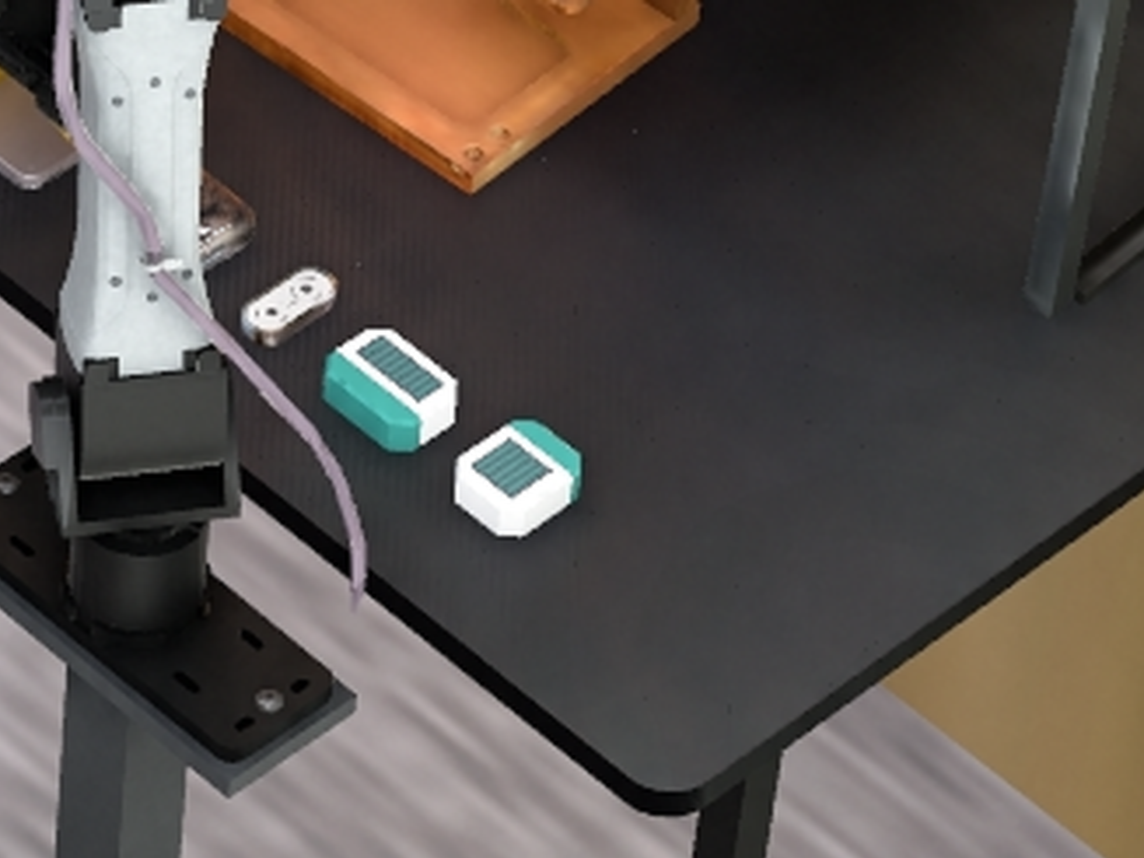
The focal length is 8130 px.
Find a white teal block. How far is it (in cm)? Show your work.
Pixel: (400, 400)
Opposite edges: (339, 349), (440, 430)
Size in the image = √((440 − 339)² + (430 − 349)²) = 129 px
Actual size ≈ 6.1 cm
Depth = focal length × actual size ÷ size in the image = 8130 × 6.1 ÷ 129 = 384.4 cm
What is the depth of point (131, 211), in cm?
353.4
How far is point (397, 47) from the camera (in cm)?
397.8
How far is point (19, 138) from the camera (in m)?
3.91
